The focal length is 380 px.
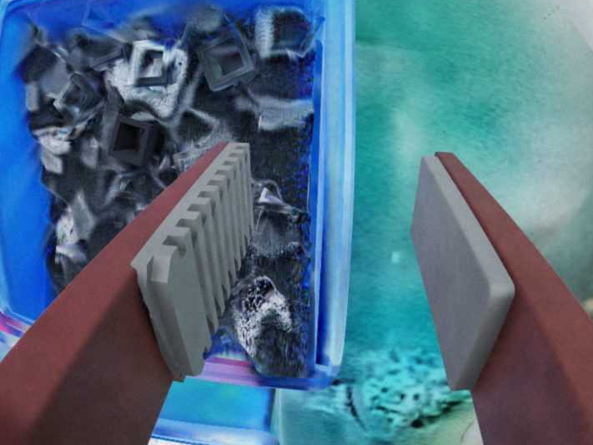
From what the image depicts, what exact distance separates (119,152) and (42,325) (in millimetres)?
91

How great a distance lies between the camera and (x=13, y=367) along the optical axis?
24mm

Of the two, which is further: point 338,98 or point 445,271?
point 338,98

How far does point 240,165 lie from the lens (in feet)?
0.221

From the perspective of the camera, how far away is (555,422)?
23mm

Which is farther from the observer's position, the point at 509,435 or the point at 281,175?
the point at 281,175

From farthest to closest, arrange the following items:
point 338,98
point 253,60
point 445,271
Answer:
point 253,60 > point 338,98 > point 445,271

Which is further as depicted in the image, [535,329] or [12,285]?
[12,285]

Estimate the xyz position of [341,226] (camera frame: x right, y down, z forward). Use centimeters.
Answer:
(1.0, 0.1, 8.2)

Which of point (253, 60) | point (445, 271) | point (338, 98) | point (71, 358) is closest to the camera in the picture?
point (71, 358)

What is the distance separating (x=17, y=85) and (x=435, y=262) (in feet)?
0.444

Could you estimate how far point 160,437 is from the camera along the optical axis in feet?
0.322

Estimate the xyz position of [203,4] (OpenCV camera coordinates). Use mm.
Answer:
(-27, -61, 93)

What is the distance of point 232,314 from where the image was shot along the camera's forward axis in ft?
0.383

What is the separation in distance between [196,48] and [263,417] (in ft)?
0.387

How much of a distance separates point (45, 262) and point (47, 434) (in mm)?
128

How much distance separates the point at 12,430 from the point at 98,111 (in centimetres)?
11.9

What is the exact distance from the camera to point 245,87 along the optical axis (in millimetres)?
103

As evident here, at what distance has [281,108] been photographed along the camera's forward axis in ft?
0.324

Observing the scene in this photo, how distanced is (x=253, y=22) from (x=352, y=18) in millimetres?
37

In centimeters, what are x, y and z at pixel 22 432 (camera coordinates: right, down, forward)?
(-2.0, 1.5, 1.9)

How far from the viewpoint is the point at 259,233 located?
11.2 cm

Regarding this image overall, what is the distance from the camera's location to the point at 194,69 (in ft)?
0.330
